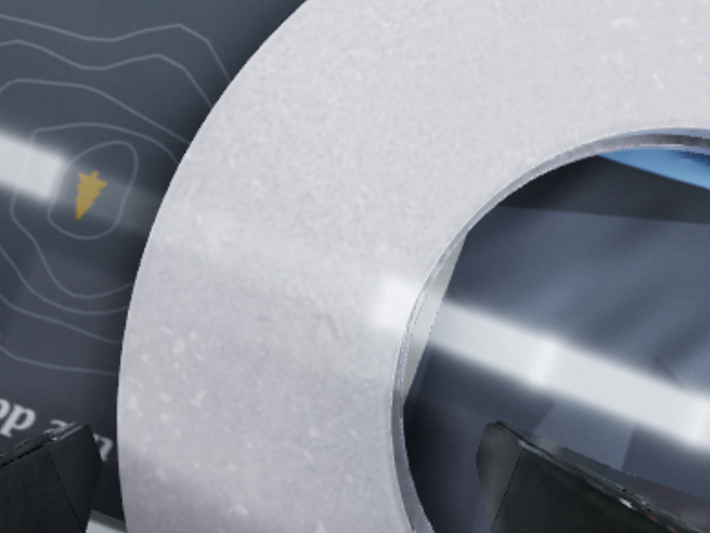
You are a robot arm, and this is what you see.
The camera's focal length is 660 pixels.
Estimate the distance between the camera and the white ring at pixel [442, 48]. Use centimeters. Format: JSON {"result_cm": 12.1}
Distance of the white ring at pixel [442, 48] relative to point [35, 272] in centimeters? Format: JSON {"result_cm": 8.9}
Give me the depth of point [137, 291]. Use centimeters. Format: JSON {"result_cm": 11.3}
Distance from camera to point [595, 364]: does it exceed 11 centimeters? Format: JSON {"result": true}
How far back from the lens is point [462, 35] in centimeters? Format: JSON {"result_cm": 12.1}
